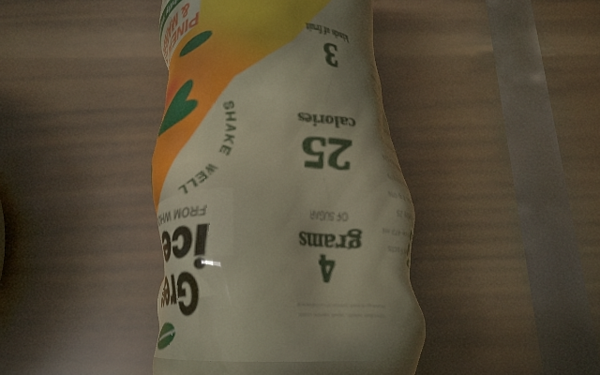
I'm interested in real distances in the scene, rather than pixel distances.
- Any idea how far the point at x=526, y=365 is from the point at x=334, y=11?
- It's about 12.2 cm.
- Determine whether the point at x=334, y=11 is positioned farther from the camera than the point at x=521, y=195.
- no
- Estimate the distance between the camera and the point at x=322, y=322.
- Approximately 12.6 cm.
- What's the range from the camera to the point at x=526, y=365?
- 17.9 cm, roughly.
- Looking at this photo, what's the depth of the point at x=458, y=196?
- Roughly 19.9 cm.
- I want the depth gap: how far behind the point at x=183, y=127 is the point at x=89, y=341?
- By about 4.5 cm.
